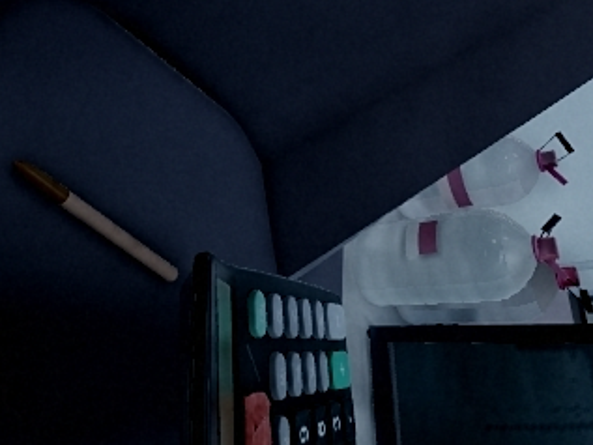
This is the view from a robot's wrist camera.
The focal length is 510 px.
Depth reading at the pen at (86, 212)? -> 27.1 cm
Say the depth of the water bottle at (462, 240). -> 147.0 cm
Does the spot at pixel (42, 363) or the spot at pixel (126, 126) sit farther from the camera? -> the spot at pixel (126, 126)
